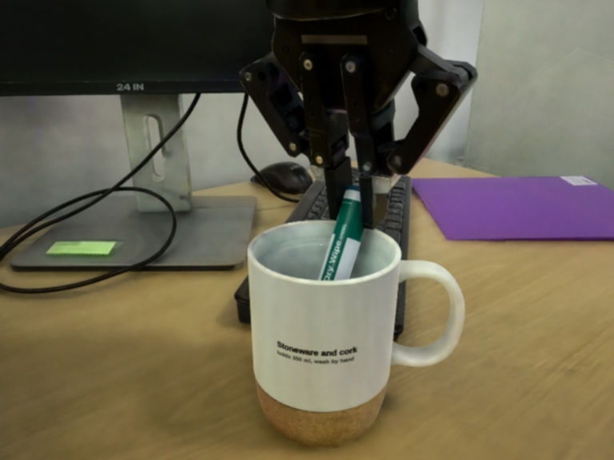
[request] How much distance separates the camera from the black cable near (4,250)?
[reply] The depth of the black cable near (4,250) is 20.6 in.
[request] The green sticky note near (83,247) or the white mug near (301,324), farther from camera?
[reply] Of the green sticky note near (83,247) and the white mug near (301,324), the more remote from the camera is the green sticky note.
[request] Tell me how far into the scene the purple sheet near (460,200) sits, measured from the camera.
[reply] The z-distance from the camera to the purple sheet near (460,200) is 27.3 in.
[request] Estimate how far from the lens the point at (527,381) is.
[reply] The distance between the lens and the point at (527,381) is 13.5 in.
[request] How far from the camera would you say the point at (507,37) is?
[reply] The estimated depth of the point at (507,37) from the camera is 36.7 in.
[request] How much farther into the scene does the point at (7,34) lie than the marker near (350,237)?
[reply] The distance from the camera to the point at (7,34) exceeds that to the marker near (350,237) by 6.4 in.
